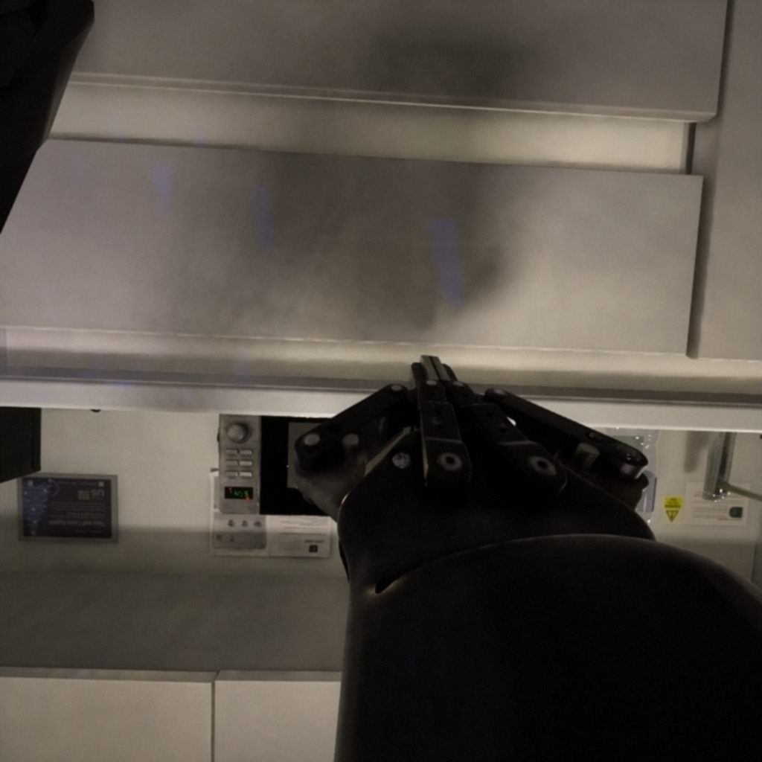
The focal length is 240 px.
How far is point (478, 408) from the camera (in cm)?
9.4
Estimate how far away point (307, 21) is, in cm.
18.6
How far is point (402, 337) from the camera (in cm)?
20.4
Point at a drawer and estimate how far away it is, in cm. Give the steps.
Pixel: (577, 242)
Endpoints: (345, 342), (353, 155)
Span in pixels = sqrt((353 - 345)**2 + (342 - 155)**2) = 187 px
Actual span ~ 15.3 cm
Distance = focal length * actual span / span in pixels = 240 * 15.3 / 187 = 19.6 cm
